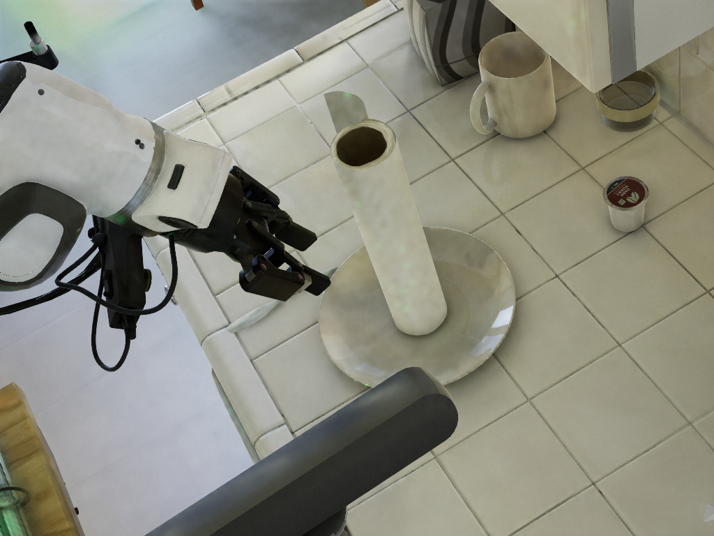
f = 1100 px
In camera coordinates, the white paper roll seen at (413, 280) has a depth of 111.2 centimetres.
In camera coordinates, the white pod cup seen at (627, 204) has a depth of 118.1 centimetres.
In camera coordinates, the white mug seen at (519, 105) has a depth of 129.0 centimetres.
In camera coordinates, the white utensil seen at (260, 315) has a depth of 126.2 centimetres.
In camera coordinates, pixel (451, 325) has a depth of 118.8 centimetres.
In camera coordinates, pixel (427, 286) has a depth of 113.3 centimetres.
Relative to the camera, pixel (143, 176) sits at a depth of 85.6 centimetres.
